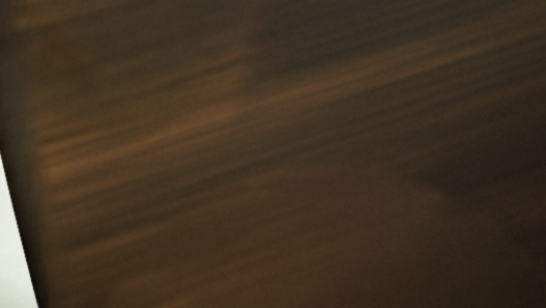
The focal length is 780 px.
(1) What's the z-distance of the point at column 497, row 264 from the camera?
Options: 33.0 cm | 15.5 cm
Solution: 15.5 cm
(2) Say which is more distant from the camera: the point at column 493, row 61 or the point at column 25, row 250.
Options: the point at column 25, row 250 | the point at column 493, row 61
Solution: the point at column 493, row 61
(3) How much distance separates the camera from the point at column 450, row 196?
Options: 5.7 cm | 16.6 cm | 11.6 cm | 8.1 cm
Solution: 16.6 cm
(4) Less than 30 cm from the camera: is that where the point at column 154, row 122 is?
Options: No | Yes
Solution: Yes
